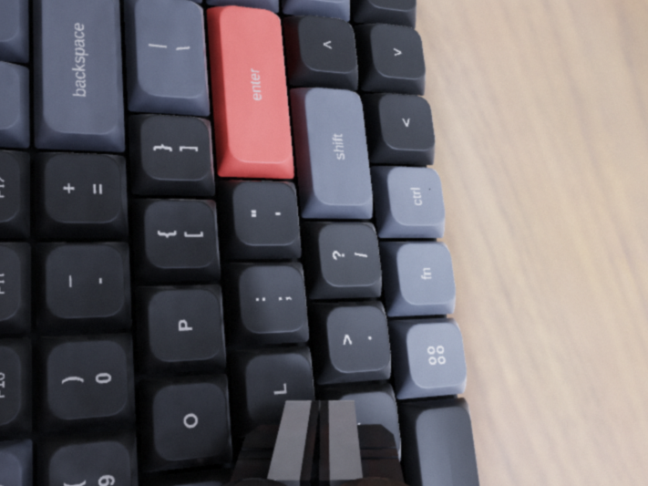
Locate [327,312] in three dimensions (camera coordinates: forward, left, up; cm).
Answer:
(16.7, -0.1, -1.5)

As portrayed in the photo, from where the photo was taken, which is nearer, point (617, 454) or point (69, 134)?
point (69, 134)

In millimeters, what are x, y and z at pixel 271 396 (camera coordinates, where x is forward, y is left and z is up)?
(158, 11, -32)

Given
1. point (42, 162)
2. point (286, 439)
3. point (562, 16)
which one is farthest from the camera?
point (562, 16)

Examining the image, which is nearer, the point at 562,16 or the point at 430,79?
the point at 430,79

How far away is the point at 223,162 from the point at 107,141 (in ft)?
0.083

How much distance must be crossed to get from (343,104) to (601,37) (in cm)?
10.9

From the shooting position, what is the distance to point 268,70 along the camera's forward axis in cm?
17.6

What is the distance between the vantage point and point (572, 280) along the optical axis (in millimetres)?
216

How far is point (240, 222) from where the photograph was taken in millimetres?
164

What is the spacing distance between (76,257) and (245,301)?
0.035 metres

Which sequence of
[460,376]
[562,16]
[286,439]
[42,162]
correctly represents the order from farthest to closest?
[562,16] → [460,376] → [42,162] → [286,439]

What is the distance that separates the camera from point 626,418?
21.1 centimetres

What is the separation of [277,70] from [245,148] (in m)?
0.022

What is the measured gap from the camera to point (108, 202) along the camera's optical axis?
0.155 m

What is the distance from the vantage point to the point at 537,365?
20.5 centimetres

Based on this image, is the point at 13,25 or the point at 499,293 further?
the point at 499,293

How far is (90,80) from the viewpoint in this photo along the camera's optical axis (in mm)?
160

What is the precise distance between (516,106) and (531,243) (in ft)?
0.138

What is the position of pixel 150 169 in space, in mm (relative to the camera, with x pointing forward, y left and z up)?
(159, 36, 16)

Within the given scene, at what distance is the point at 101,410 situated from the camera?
0.144 m

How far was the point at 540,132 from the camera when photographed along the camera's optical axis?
0.225 m

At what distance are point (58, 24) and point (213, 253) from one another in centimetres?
5.8
